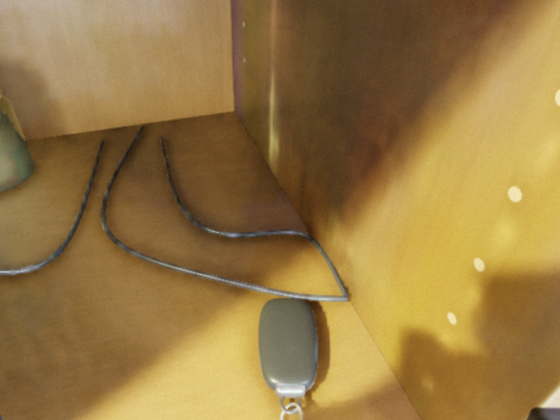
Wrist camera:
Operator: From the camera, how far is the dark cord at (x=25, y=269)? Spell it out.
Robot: two hundred sixty-four millimetres
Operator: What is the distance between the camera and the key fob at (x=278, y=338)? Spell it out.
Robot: two hundred twenty-four millimetres
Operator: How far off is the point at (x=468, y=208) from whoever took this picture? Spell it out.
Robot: one hundred fifty millimetres
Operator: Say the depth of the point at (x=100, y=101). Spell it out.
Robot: three hundred ninety-one millimetres
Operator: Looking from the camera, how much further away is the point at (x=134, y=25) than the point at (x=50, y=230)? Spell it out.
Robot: sixty-three millimetres
